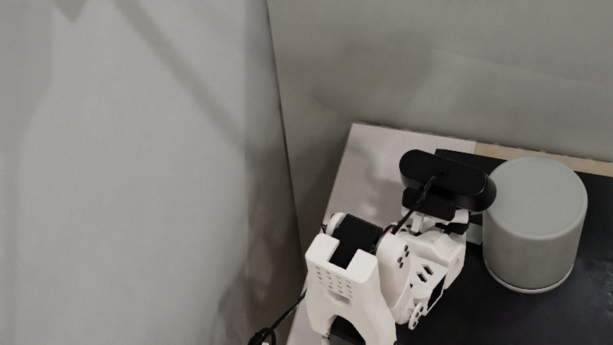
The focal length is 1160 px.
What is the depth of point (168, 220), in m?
0.95
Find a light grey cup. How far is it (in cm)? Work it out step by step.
Location: (529, 233)
Endpoints: (509, 289), (542, 156)
Size in pixels = sqrt((542 - 509)^2 + (289 - 156)^2) = 137 px
True size ≈ 12.9 cm
Distance = focal length * true size / size in pixels = 1160 * 12.9 / 137 = 109.2 cm
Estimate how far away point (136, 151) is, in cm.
84.9
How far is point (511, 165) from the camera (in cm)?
105.8
